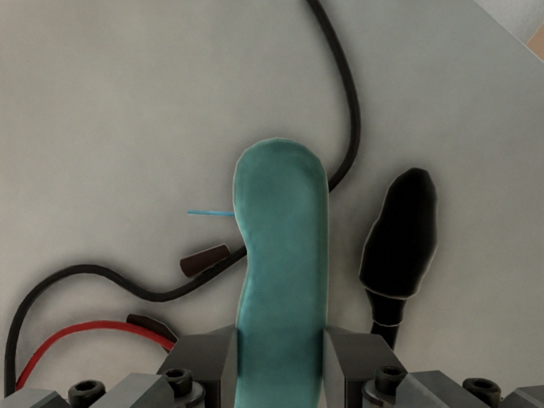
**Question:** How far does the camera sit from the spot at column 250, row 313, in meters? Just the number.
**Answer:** 0.113

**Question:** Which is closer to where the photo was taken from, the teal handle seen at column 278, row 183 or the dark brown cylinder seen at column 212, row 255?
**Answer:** teal handle

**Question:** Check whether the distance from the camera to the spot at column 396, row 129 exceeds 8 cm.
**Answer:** Yes

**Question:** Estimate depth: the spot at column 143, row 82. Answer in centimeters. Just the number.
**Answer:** 13.7

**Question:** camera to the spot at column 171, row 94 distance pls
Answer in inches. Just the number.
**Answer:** 5.4

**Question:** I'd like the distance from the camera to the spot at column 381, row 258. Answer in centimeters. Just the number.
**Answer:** 12.4

